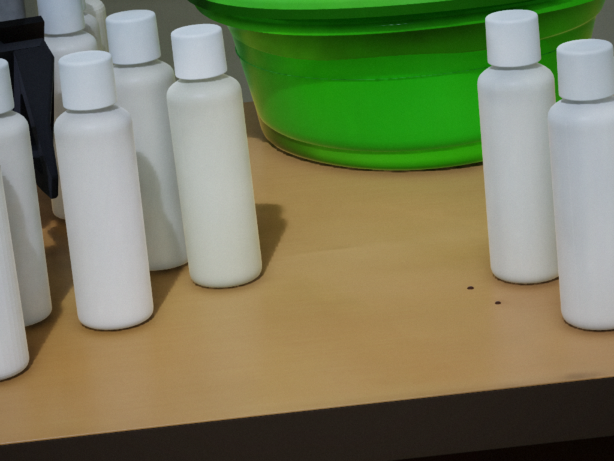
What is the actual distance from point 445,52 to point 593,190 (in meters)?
0.240

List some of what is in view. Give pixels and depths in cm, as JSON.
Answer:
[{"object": "white bottle", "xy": [98, 140], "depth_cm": 89.3}]

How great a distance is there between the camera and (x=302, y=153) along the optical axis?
3.781ft

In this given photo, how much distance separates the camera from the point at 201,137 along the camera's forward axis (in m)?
0.942

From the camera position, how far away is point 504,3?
104.4cm

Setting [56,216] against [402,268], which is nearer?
[402,268]

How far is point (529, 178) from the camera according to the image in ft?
3.026

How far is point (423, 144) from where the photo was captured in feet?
3.630

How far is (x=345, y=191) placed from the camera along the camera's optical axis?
3.607 feet

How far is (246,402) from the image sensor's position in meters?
0.837

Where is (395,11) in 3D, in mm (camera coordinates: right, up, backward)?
(48, 119, -1037)

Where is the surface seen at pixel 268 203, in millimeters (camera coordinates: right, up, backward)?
(-22, 15, -1088)

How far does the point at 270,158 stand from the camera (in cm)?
116.8

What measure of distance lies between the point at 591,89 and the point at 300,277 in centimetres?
20.2

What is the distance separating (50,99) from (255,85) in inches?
8.61

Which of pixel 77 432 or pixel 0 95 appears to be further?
pixel 0 95

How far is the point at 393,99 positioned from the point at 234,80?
0.539 feet

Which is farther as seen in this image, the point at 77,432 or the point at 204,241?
the point at 204,241
